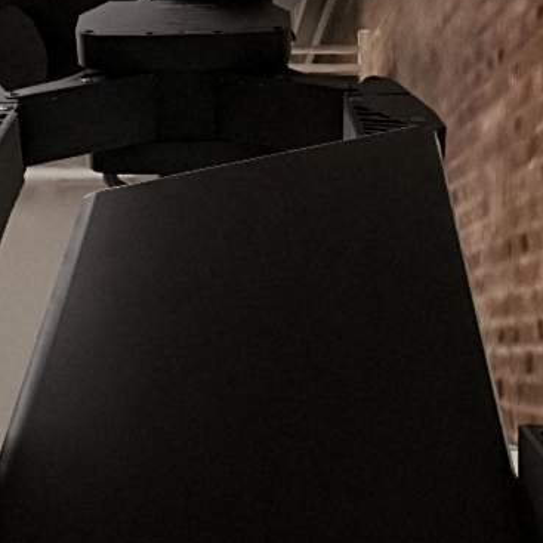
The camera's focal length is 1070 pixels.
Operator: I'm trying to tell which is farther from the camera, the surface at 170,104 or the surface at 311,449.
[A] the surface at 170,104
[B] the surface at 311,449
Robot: [A]
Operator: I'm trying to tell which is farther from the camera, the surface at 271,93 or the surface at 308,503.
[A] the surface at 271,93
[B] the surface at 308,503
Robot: [A]
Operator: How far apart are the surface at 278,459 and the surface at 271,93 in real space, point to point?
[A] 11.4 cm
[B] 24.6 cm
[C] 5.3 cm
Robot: [B]
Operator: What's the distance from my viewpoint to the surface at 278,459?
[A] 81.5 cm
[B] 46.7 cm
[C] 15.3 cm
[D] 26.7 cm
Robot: [C]
